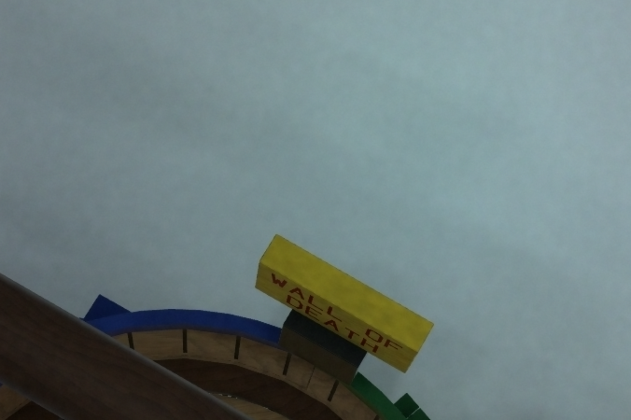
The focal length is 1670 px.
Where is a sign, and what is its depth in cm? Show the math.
Position in the image: (354, 314)
Endpoints: (256, 277), (410, 365)
Size in pixels = √((410 - 256)² + (365 - 277)²) = 177 px
Real size ≈ 5.4 cm
Depth = focal length × real size / size in pixels = 1670 × 5.4 / 177 = 50.9 cm
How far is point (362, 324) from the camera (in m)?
0.494
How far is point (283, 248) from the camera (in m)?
0.494
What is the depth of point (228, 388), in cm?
60.3
